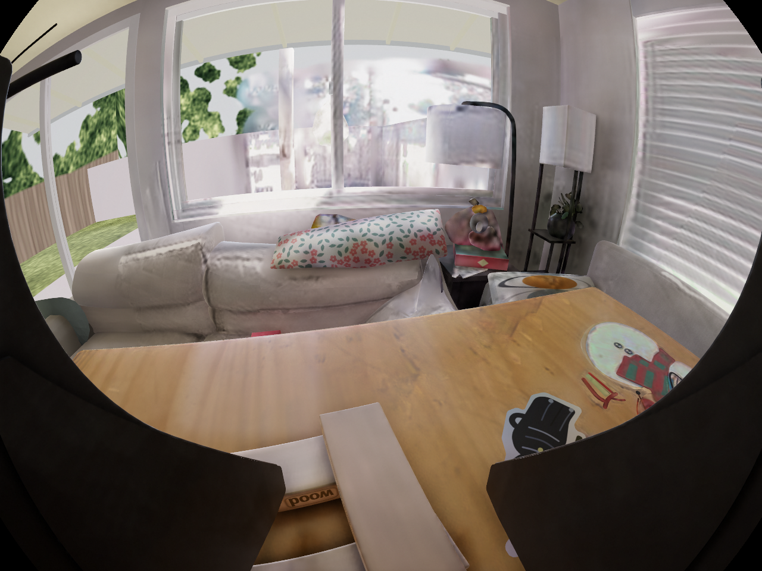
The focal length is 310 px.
Prompt: In which lateral direction, left or right, does the surface at [418, 400] sit relative to the gripper?
[A] left
[B] right
Response: B

Prompt: How far must the end effector move forward until its tips are level with the surface at [441, 404]?
[A] 3.2 cm
[B] 6.7 cm
[C] 13.7 cm
Response: B

Prompt: Checking alignment with the surface at [309, 513]: does the arm go left or right?
[A] right
[B] left
Response: B

Prompt: Along the direction of approach, how far does the surface at [309, 513] lie ahead of the tips, in cm?
Response: 0.7 cm

Prompt: The surface at [441, 404] is to the right of the end effector, true?
[A] Yes
[B] No
Response: A

Prompt: Should the arm shift up or down, in the image from its camera, to be aimed at the surface at [309, 513]?
[A] up
[B] down
Response: B

